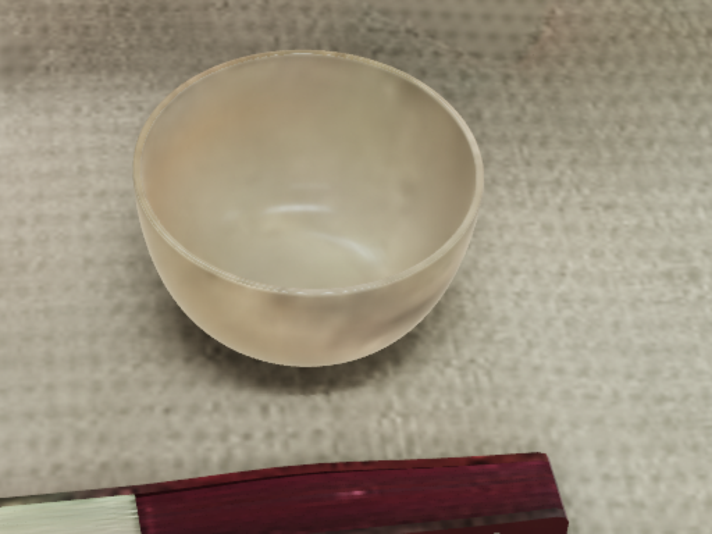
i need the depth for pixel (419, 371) Approximately 859 millimeters.
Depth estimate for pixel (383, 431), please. The camera is 839 millimeters from pixel (383, 431).
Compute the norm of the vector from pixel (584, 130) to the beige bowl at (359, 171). That's roughly 101 millimeters.
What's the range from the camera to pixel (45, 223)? Close to 898 millimeters.
